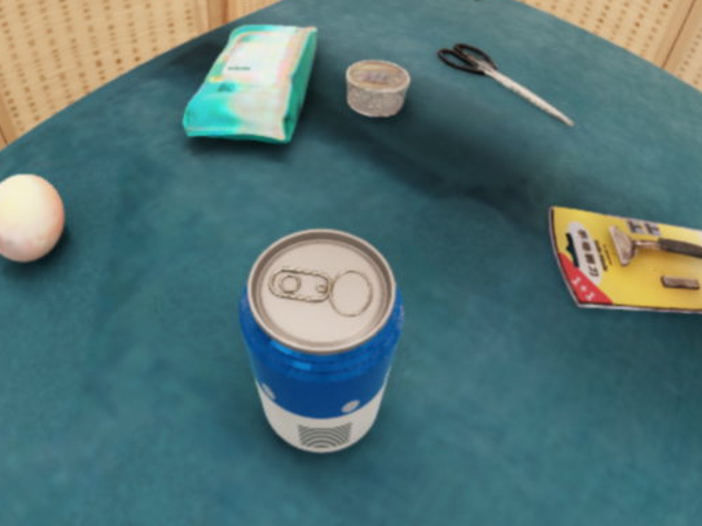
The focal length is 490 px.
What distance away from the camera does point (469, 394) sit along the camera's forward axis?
0.915 ft

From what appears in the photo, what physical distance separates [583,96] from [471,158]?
0.22 meters

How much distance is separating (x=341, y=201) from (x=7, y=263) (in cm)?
27.1

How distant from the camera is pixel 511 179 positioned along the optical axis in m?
0.40

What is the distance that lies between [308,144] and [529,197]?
7.64 inches

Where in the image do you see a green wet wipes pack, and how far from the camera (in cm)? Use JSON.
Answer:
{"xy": [234, 89], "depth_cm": 39.1}

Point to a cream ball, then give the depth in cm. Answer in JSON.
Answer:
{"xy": [17, 201], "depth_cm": 27.6}

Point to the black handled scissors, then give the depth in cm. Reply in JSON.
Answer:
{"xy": [477, 67], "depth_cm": 51.1}

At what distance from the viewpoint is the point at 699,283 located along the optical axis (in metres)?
0.34

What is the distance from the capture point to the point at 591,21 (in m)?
0.99

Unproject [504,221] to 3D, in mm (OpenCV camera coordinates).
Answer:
(121, -33, 369)

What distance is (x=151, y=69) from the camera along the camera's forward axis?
48.4 cm

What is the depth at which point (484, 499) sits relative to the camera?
23.9 centimetres

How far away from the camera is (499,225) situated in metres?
0.37

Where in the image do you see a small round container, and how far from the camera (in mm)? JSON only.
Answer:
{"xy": [378, 110], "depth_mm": 435}

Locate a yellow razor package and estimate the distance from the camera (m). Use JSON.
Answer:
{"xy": [624, 280], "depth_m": 0.336}

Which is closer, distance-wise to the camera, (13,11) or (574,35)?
(574,35)

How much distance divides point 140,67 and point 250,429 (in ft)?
1.40

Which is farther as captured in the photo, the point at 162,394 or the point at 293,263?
the point at 162,394

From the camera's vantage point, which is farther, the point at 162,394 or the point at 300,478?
the point at 162,394

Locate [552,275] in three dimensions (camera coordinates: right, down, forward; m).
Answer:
(0.149, 0.009, 0.339)

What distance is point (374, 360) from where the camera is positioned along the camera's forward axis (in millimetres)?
175
